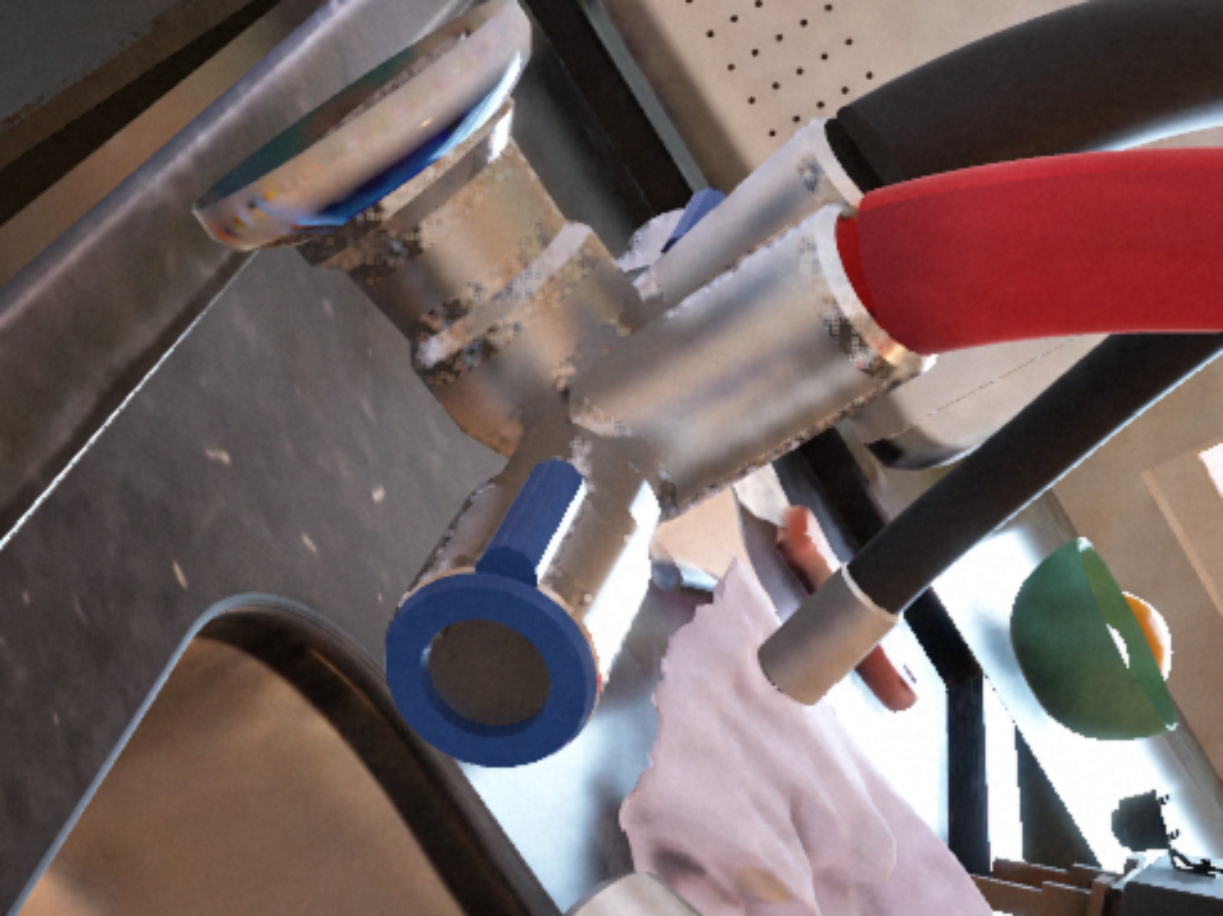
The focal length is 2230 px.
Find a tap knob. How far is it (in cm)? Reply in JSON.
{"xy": [493, 659], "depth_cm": 24.8}
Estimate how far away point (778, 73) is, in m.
1.142
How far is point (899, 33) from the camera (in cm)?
112.3
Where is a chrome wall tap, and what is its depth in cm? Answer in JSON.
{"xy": [773, 323], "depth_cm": 26.3}
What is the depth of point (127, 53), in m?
1.819
